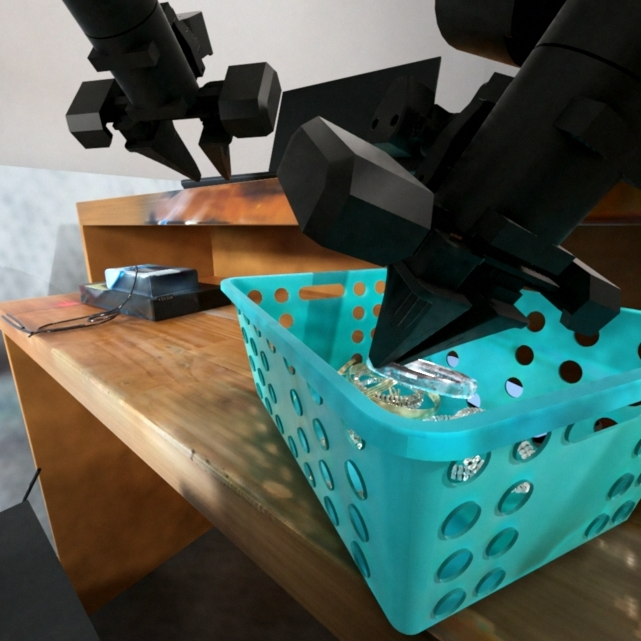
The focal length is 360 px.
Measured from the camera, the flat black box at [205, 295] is 27.5 inches away.
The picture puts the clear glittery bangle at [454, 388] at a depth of 7.7 inches.
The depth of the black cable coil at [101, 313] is 22.9 inches.
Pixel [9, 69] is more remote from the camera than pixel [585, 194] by 27.2 inches.
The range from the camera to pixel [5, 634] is 6.0 inches.
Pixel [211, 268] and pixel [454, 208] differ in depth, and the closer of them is pixel [454, 208].
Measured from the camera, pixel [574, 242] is 21.3 inches away.
